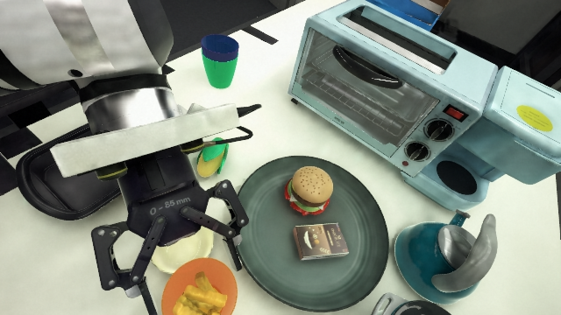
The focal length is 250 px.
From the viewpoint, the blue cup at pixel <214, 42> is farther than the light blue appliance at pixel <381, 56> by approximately 151 millimeters.
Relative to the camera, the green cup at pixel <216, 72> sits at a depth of 539 millimeters.
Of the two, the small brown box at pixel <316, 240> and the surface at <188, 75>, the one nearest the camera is the small brown box at pixel <316, 240>.
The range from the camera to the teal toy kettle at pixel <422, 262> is 371 millimeters.
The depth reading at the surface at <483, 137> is 379 millimeters.
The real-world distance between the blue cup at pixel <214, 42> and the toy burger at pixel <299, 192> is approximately 390 millimeters.
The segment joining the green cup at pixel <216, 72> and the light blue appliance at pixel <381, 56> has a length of 328 millimeters.
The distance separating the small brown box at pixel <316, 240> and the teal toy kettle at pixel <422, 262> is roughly 156 millimeters.
